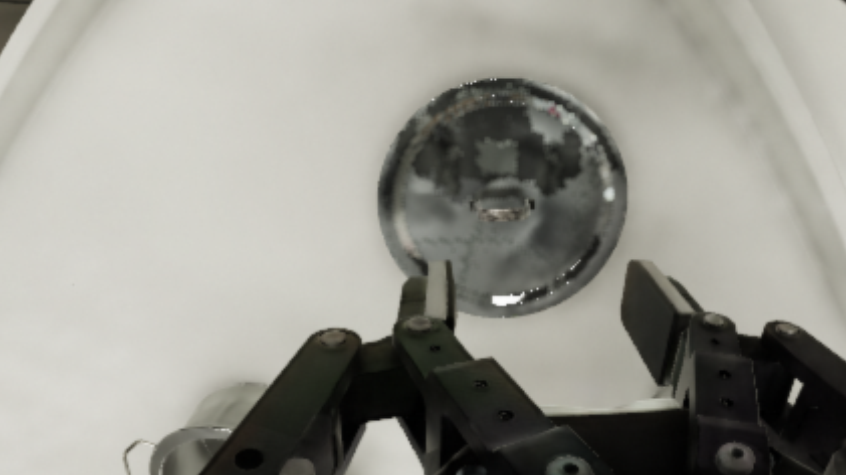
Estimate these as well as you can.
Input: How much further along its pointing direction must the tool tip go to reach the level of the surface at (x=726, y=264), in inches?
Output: 2.3
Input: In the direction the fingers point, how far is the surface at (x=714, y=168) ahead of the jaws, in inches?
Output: 2.3
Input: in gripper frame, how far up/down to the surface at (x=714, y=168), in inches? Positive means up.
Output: 1.0
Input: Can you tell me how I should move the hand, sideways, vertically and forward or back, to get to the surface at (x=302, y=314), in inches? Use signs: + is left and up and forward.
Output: 3.6, -1.9, 2.5
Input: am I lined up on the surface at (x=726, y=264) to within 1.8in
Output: no
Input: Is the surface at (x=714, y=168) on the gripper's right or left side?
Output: right
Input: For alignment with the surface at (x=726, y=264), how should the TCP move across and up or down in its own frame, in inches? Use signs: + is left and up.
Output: -4.0, -0.8
